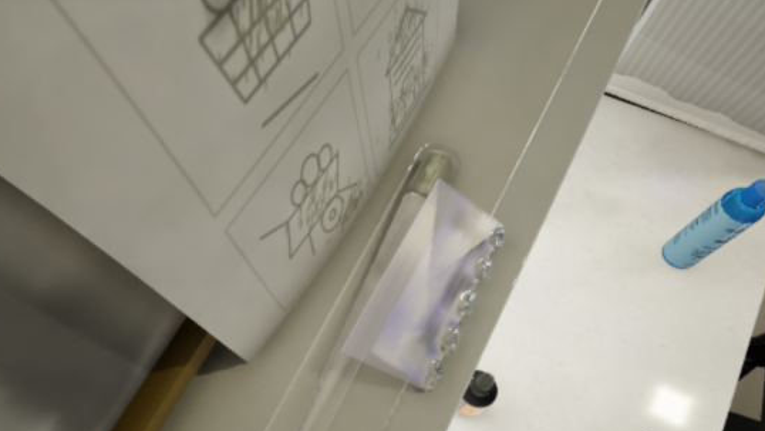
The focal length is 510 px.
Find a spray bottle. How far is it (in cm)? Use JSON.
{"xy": [737, 219], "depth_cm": 60.1}
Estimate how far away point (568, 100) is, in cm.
21.5
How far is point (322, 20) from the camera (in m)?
0.121
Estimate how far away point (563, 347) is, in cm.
70.4
